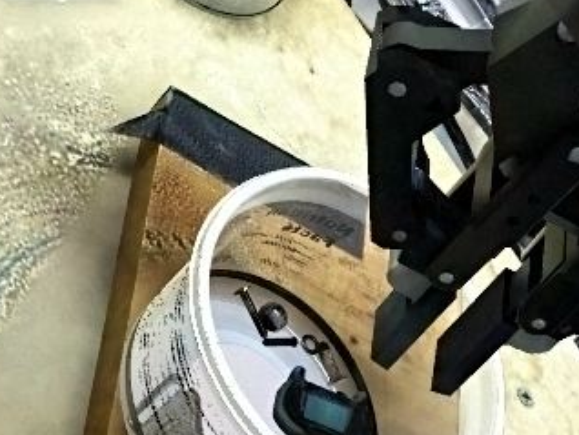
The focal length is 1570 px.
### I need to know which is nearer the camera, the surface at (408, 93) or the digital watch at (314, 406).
Closer: the surface at (408, 93)

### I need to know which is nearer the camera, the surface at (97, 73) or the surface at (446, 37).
Closer: the surface at (446, 37)

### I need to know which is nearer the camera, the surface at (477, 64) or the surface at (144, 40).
Closer: the surface at (477, 64)

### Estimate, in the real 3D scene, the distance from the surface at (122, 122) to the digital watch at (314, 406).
Around 122 mm.

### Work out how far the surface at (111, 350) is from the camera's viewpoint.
The depth is 504 mm.

